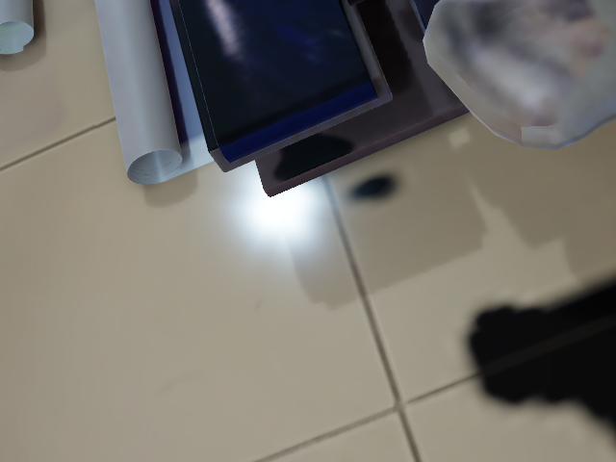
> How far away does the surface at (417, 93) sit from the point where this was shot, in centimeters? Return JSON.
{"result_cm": 101.0}
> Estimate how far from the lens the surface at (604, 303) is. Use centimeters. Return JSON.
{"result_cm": 87.1}
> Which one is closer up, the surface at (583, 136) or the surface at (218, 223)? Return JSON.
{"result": "surface at (583, 136)"}
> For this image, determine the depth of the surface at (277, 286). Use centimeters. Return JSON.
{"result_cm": 97.8}
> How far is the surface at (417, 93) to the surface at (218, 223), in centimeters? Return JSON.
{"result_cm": 21.4}
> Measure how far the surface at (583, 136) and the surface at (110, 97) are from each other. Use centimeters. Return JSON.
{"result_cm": 55.1}
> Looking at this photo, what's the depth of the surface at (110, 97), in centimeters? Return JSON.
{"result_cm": 116.0}
